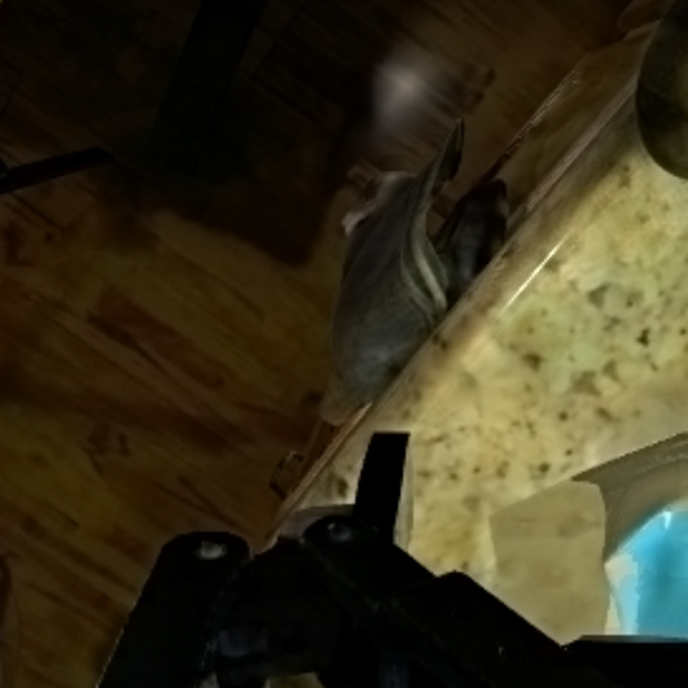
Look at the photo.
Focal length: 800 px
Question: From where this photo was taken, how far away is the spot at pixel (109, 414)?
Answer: 1372 mm.

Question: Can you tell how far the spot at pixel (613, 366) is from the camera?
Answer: 270 mm.

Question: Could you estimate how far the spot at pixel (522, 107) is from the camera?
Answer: 1100 mm.

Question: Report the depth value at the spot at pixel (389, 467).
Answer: 141 mm.

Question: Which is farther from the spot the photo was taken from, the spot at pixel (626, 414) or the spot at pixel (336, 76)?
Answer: The spot at pixel (336, 76).

